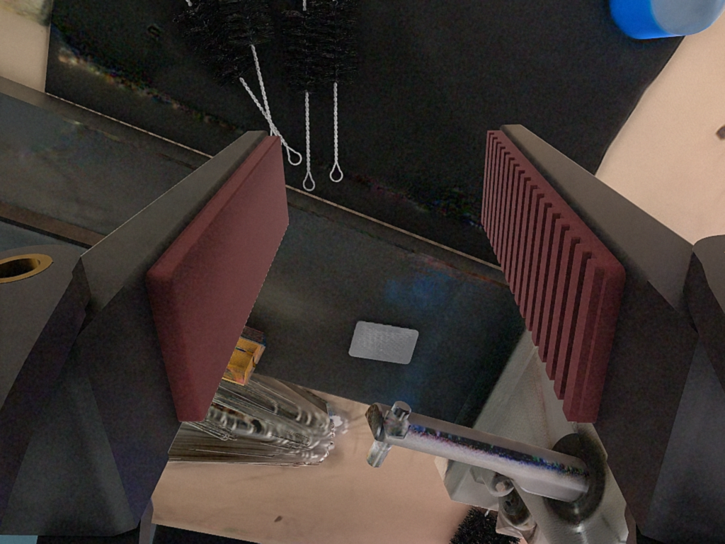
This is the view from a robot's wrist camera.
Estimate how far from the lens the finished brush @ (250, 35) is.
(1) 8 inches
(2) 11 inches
2
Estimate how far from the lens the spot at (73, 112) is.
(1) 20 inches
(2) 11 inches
2
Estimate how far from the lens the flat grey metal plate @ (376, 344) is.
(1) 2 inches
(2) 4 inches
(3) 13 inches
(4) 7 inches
3
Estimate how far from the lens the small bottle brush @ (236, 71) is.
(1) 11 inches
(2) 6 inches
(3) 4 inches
1
